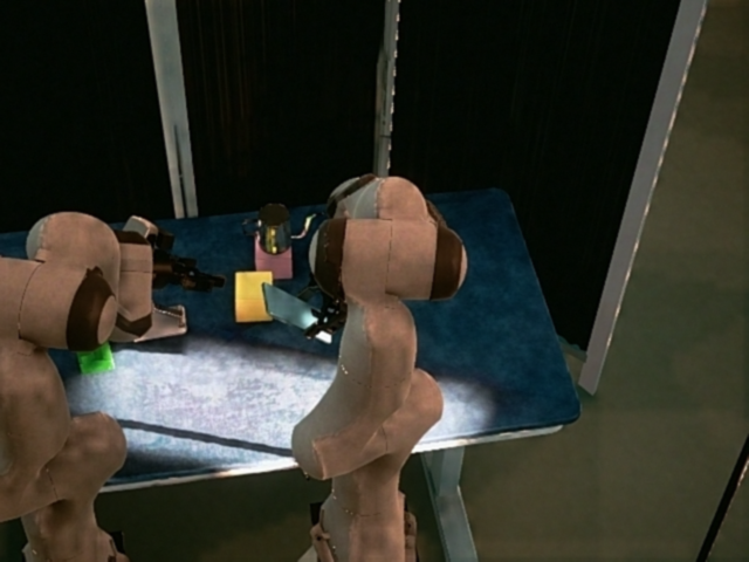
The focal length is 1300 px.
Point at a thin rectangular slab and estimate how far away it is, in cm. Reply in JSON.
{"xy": [276, 307], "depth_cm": 235.4}
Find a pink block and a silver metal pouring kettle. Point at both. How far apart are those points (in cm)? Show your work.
Pink block: pixel (281, 265), depth ~ 263.8 cm
Silver metal pouring kettle: pixel (268, 217), depth ~ 258.1 cm
Difference in the image plane ~ 9.7 cm
Depth difference = 263.8 - 258.1 = 5.7 cm
Distance = sqrt(difference in the image plane**2 + depth difference**2) = sqrt(9.7**2 + 5.7**2) = 11.3 cm
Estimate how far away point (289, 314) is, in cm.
237.3
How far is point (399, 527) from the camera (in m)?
2.194
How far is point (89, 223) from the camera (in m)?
1.826
